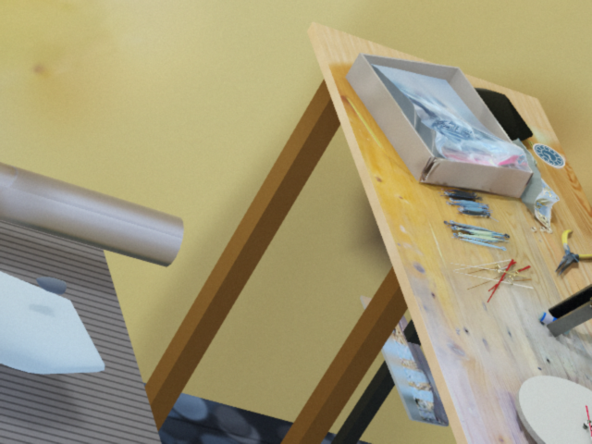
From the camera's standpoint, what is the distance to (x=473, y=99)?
3675 mm

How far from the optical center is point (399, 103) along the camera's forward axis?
3.55 meters

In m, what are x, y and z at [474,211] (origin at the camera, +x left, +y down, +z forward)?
(-0.276, -0.016, 3.439)

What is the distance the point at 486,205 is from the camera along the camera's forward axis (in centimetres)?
346.6

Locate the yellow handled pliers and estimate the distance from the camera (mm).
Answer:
(573, 258), 3454 mm

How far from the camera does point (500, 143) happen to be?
139.29 inches

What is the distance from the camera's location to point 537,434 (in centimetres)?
296.3

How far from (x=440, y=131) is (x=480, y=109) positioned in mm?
171

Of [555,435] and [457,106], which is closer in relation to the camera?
[555,435]

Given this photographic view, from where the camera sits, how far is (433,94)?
3.60 metres

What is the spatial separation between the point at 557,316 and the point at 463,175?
308mm

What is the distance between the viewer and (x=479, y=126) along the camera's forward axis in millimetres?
3606

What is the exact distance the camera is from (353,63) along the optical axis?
3.59 meters

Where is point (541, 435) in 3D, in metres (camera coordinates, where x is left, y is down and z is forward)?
(-0.326, 0.283, 2.966)

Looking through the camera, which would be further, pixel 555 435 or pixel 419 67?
pixel 419 67

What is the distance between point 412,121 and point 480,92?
0.26m

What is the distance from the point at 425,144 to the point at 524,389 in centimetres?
53.3

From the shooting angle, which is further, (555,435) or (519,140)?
(519,140)
